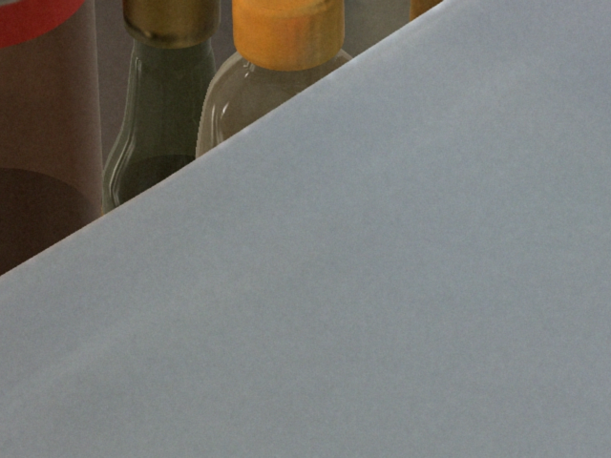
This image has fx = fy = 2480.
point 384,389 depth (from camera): 498 millimeters
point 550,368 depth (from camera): 502 millimeters
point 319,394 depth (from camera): 497 millimeters
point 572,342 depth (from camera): 508 millimeters
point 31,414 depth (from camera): 494 millimeters
